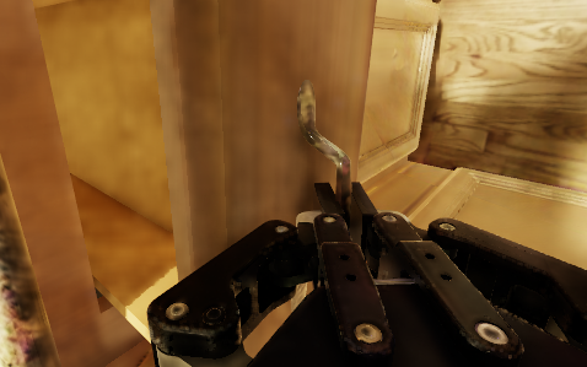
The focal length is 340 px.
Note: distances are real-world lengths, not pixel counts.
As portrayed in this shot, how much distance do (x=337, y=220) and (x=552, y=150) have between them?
32.73 inches

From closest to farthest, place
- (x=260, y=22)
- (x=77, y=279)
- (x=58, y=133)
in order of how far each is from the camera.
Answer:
(x=260, y=22), (x=58, y=133), (x=77, y=279)

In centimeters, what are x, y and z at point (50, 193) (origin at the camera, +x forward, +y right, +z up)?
(21.8, -16.7, -0.7)

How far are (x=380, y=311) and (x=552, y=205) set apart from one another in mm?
677

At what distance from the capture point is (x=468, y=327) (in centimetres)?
7.6

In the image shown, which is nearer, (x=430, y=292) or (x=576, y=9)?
(x=430, y=292)

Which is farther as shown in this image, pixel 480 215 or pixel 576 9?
pixel 576 9

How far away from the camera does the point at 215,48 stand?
104 mm

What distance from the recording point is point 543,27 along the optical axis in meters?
0.70

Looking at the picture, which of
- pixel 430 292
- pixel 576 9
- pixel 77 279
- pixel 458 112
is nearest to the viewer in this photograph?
pixel 430 292

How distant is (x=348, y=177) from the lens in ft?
0.48

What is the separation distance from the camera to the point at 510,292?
0.11 m

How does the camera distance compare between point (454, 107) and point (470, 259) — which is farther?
point (454, 107)

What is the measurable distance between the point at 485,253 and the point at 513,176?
2.728 feet

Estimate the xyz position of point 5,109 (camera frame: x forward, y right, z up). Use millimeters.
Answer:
(185, -172, 44)

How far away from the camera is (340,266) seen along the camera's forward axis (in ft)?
0.31

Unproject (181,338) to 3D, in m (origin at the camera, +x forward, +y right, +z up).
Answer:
(0.078, -0.026, -0.036)

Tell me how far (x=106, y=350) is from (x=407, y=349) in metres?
0.30

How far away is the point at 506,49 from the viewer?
74.9 cm

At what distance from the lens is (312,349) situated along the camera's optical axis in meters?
0.08

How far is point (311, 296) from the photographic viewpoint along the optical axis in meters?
0.09

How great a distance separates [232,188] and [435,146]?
0.87 meters

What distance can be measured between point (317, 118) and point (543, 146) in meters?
0.80
